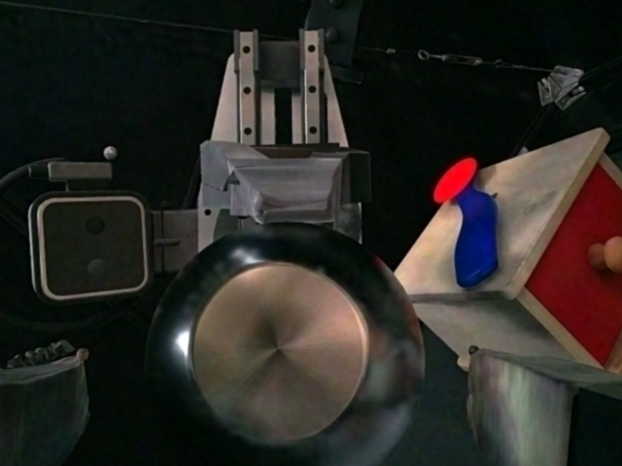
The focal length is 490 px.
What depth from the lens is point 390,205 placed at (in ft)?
1.943

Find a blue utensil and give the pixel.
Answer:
(483, 225)

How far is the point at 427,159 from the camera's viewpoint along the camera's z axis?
622mm

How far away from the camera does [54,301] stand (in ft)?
0.654

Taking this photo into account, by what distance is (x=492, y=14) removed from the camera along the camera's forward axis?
66.9 cm

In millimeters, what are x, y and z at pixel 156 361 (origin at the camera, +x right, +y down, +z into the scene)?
(-24, 20, 77)

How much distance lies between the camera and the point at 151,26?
0.511m

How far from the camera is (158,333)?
0.079m

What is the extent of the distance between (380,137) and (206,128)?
0.695ft

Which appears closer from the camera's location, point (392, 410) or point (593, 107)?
point (392, 410)

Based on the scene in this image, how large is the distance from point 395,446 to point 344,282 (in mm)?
28

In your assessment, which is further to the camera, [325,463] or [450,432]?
[450,432]

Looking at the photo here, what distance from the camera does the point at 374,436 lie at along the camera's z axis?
7.3 cm

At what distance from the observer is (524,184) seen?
0.366 metres

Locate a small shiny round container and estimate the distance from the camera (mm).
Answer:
(329, 381), 70 mm

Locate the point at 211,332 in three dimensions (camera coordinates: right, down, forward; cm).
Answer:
(-1.5, 1.5, 7.3)

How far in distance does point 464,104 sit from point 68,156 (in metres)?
0.485

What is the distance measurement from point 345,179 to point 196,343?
0.236 ft

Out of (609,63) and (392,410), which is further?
(609,63)
